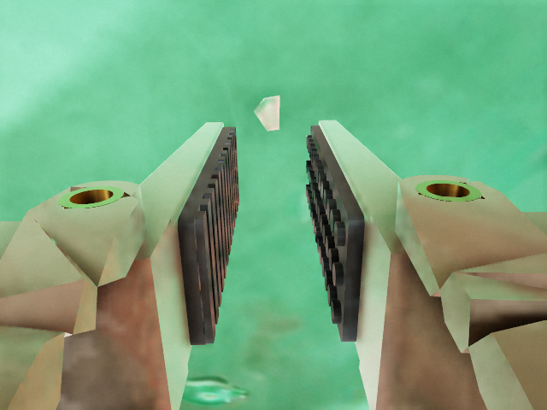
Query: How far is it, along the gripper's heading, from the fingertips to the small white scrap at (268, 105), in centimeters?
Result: Roughly 3.5 cm
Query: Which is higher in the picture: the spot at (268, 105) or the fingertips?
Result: The spot at (268, 105)
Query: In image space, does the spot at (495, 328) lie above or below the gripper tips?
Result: Below
